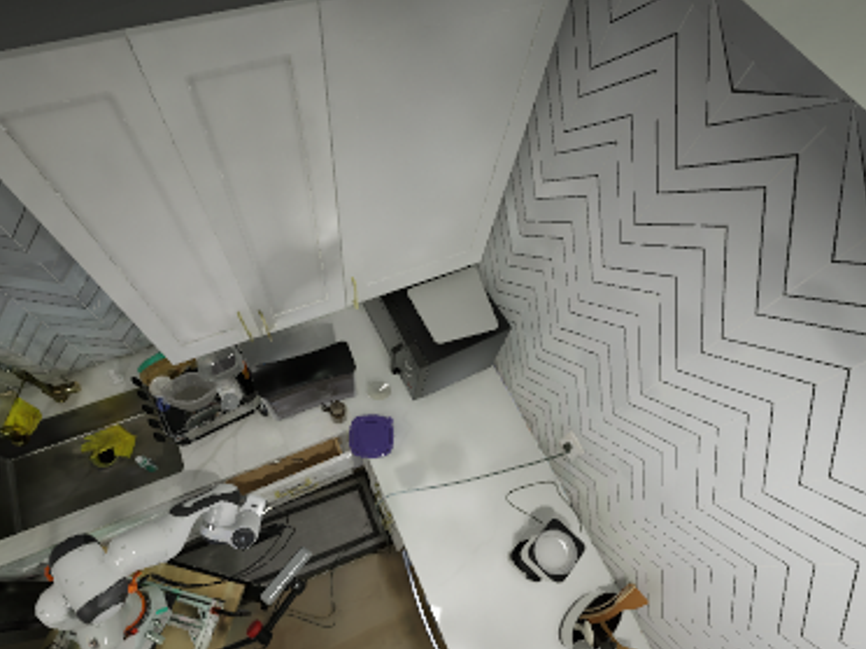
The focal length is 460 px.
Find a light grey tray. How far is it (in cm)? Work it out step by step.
Pixel: (464, 315)
Edges: (421, 319), (486, 296)
Span in the image = √((486 − 421)² + (319 − 296)²) = 69 px
Actual span ≈ 25.2 cm
Depth = focal length × actual span / span in the image = 460 × 25.2 / 69 = 168.0 cm
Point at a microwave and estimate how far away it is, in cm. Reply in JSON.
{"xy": [429, 371], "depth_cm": 163.6}
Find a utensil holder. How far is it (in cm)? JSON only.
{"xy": [592, 615], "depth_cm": 153.8}
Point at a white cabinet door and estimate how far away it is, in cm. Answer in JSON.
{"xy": [226, 70], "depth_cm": 79.7}
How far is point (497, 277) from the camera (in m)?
1.664
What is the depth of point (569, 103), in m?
1.055
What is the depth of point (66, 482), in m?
1.898
